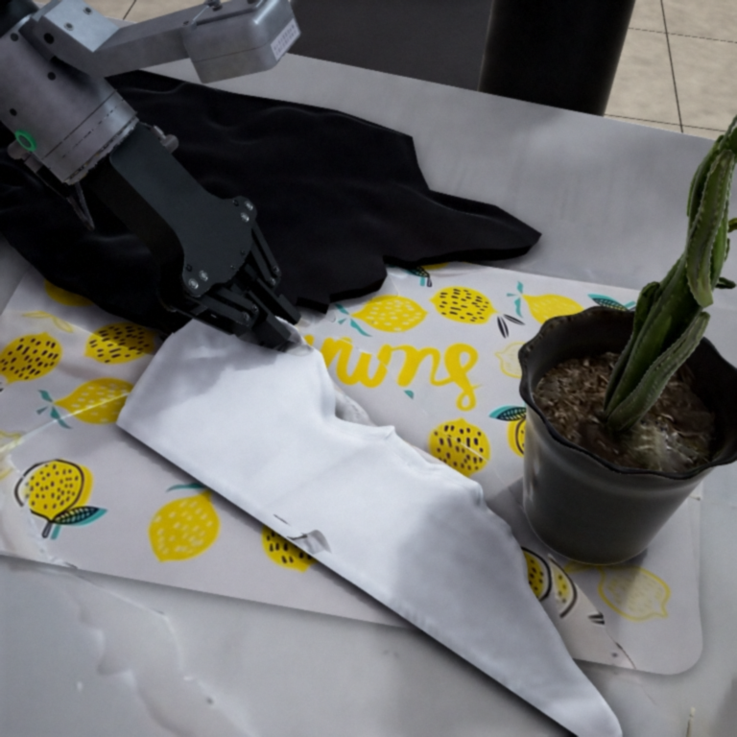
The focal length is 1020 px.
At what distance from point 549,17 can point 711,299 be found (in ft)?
1.804

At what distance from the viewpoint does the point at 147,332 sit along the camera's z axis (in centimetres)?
65.8

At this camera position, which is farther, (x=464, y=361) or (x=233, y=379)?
(x=464, y=361)

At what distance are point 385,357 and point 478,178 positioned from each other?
22.4 cm

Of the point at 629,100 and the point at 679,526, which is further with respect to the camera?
the point at 629,100

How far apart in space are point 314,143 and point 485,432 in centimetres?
31.0

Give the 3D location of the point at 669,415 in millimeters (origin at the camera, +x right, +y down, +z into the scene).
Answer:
(158, 24, 538)

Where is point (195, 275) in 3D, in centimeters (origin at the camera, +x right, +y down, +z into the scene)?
(-9.7, -5.2, 57.0)

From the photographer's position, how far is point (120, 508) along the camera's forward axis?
56.1 cm

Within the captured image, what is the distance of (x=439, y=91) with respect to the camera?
90.2 centimetres

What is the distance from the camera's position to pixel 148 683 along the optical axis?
0.495 meters

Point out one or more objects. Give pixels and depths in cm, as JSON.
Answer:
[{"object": "lemon placemat", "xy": [696, 499], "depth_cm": 59.8}, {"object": "white shirt", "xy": [444, 525], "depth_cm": 55.5}, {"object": "black pot", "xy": [579, 487], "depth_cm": 50.7}]

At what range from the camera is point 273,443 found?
58.2 cm

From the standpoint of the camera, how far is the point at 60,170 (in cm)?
55.7

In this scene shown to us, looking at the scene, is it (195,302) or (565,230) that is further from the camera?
(565,230)

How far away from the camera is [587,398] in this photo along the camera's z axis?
0.538 metres

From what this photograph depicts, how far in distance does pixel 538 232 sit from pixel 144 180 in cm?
31.5

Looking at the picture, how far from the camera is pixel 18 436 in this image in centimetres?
59.0
